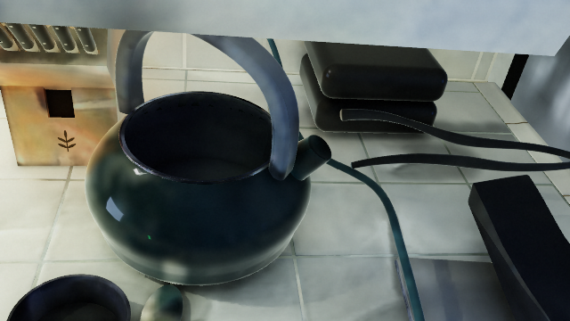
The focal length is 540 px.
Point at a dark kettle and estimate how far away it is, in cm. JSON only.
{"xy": [156, 172], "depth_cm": 42.0}
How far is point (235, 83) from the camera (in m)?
0.756
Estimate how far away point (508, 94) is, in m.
0.839
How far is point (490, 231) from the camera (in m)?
0.495
